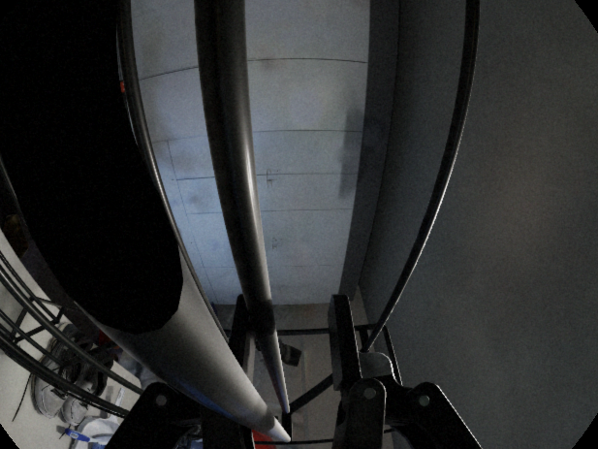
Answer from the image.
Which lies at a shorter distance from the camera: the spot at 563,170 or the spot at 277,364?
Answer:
The spot at 277,364.
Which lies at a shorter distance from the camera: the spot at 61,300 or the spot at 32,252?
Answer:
The spot at 32,252.
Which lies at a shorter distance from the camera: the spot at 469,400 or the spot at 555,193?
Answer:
The spot at 555,193.
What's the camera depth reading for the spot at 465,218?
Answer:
Approx. 1421 millimetres.
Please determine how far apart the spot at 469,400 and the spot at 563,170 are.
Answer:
Approx. 1534 millimetres.
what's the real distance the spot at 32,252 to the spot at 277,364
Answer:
Approx. 1673 millimetres.
